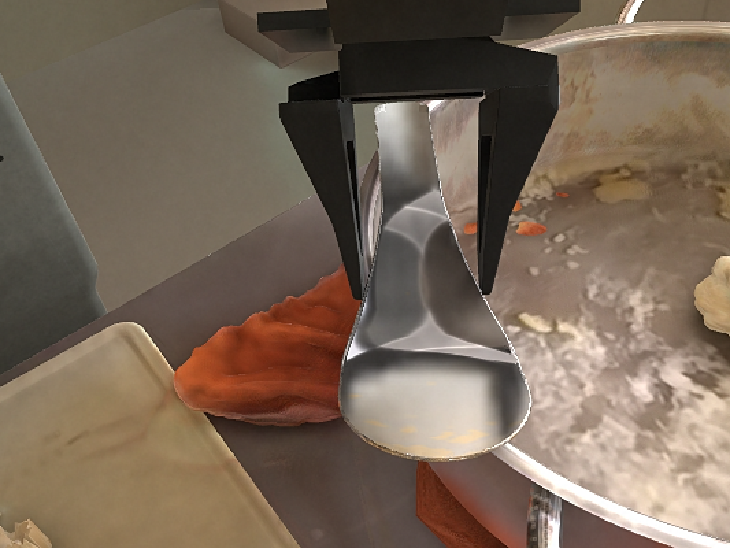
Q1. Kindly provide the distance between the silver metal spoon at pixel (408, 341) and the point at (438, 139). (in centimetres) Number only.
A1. 17.3

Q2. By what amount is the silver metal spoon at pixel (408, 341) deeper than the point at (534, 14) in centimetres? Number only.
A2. 3.9

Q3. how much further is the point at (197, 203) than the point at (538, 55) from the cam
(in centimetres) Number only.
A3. 176.8

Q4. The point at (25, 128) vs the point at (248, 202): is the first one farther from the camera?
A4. no

